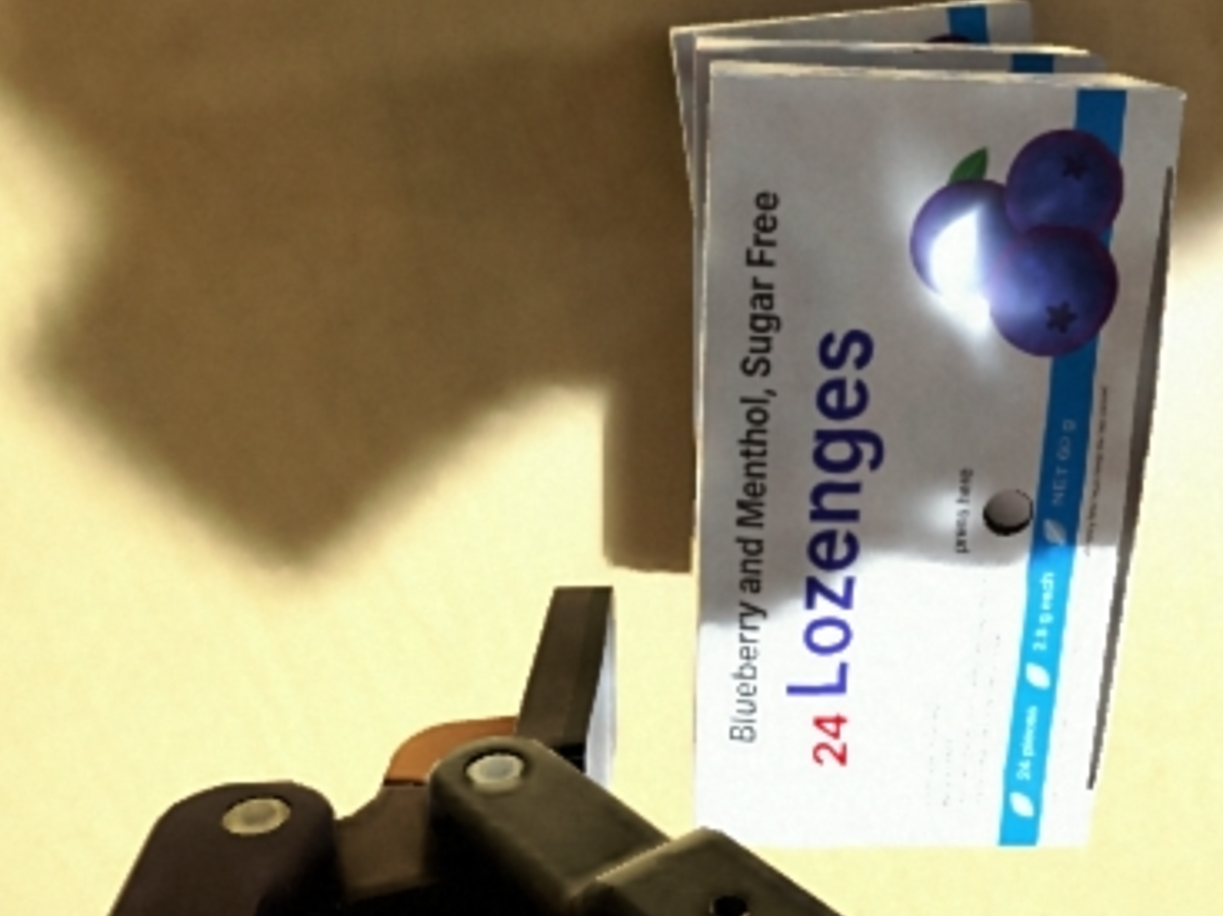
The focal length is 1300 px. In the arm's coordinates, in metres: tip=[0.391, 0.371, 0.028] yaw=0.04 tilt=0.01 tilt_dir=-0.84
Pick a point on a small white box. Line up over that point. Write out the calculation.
Small white box: at (898, 571)
Going straight down, the gripper lands at: (922, 536)
Gap right in the picture ≈ -0.003 m
Gap up in the picture ≈ -0.005 m
Picture right, in the arm's axes = (cos(yaw), sin(yaw)) = (cos(0.04), sin(0.04)) = (0.999, 0.040)
Picture up, in the arm's axes = (-sin(yaw), cos(yaw)) = (-0.040, 0.999)
Move = gap right × picture right + gap up × picture up = -0.003 × (0.999, 0.040) + (-0.005) × (-0.040, 0.999) = (-0.003, -0.005) m
New position = tip + move = (0.391, 0.371) + (-0.003, -0.005) = (0.388, 0.366) m
Length of the move = √((-0.003)² + (-0.005)²) = 0.006 m
Lined up already (within 0.02 m)? 0.006 < 0.02, so yes
